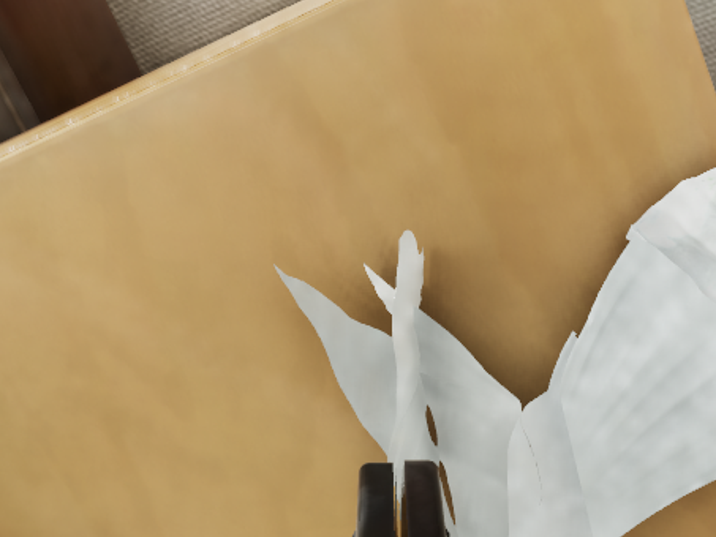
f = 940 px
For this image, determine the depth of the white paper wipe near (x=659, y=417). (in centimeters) 21.5
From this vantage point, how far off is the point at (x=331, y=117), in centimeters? 22.1
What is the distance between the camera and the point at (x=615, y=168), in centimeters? 22.1
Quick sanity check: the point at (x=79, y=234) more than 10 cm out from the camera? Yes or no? yes
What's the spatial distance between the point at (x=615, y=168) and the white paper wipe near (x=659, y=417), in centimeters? 5.9
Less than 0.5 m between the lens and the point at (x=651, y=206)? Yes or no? yes
